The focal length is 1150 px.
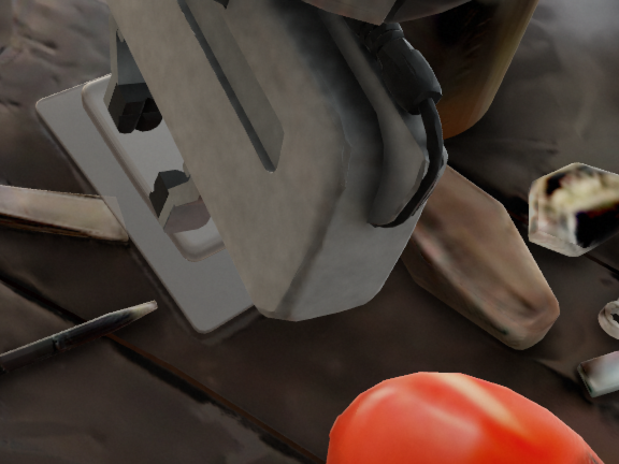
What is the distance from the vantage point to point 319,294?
31.8 cm

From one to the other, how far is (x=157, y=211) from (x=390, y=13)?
0.703 ft

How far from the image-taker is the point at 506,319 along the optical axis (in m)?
0.502

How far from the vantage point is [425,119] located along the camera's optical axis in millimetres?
277

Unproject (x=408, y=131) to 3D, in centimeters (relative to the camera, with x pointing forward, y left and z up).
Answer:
(28.1, -2.4, 2.4)

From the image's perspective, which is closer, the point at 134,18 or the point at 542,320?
the point at 134,18

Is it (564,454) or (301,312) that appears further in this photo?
(564,454)

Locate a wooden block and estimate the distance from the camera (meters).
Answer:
[472,266], 0.509 meters

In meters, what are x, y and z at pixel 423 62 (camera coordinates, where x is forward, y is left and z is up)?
(0.280, -0.028, 0.041)

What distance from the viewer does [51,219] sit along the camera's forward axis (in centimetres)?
52.0

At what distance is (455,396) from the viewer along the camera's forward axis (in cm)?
42.4

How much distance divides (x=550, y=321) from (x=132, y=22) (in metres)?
0.235

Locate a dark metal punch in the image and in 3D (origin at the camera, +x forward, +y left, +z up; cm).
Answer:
[130, 316], at (49.5, 7.7, -3.6)

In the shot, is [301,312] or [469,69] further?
[469,69]

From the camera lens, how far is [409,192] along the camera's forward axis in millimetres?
284

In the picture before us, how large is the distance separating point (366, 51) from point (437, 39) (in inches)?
8.22

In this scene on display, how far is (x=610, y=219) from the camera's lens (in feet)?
1.751

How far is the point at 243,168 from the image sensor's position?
32.2cm
